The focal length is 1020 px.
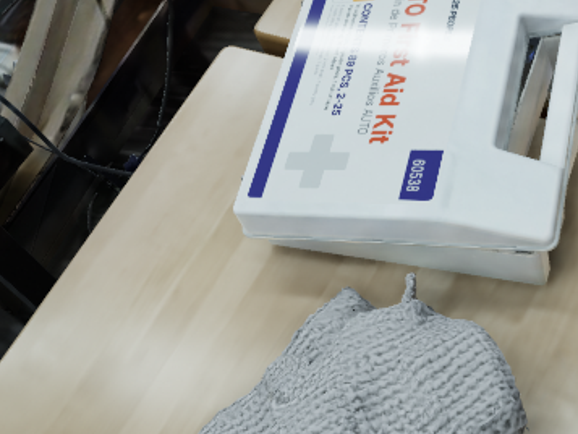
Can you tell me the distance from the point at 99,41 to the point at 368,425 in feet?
6.012

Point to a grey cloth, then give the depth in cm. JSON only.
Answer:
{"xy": [347, 400], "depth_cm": 53.2}

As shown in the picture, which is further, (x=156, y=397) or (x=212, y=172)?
(x=212, y=172)

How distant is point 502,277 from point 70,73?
5.713 ft

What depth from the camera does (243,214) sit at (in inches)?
25.43

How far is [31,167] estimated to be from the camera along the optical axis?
7.019 feet

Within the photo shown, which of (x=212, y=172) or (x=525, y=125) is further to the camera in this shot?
(x=212, y=172)

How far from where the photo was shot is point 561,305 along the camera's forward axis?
1.990ft

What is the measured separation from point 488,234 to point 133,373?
0.855ft

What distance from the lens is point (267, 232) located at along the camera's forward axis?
656mm

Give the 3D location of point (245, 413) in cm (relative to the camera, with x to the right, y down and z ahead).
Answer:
(-2.6, 11.9, 61.9)

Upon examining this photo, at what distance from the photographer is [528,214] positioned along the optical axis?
58.7 cm

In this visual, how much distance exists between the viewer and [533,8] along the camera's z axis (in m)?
0.668

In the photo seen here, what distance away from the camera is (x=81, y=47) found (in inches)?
88.28

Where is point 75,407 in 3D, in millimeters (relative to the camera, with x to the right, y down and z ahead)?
(-144, 128, 691)

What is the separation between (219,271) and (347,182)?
0.134 metres

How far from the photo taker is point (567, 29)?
0.665m

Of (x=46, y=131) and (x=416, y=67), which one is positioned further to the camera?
(x=46, y=131)
